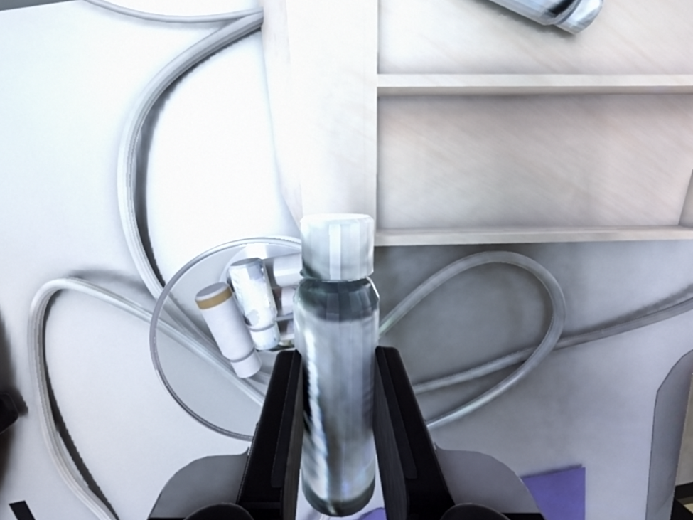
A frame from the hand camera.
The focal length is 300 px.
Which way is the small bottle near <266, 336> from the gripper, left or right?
left
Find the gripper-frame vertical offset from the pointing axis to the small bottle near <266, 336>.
down by 5.0 cm
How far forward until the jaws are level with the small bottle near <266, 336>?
roughly 9.9 cm
